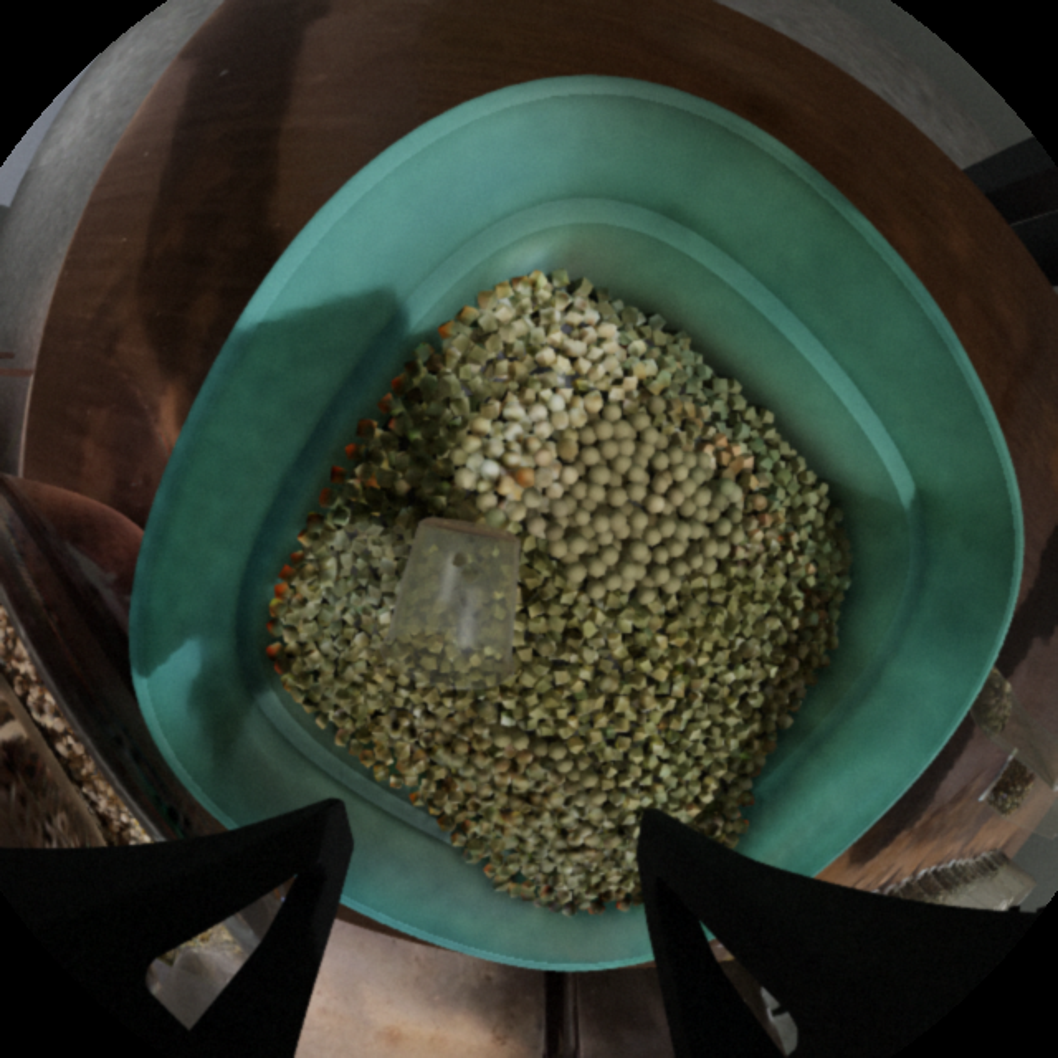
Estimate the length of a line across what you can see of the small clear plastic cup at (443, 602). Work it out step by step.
Actual size ≈ 3.6 cm
Edges: (398, 593), (514, 616)
Size in the image = √((514 − 398)² + (616 − 593)²) = 118 px
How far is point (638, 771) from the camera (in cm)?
15.4
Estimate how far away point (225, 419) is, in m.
0.080
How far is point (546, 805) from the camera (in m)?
0.158
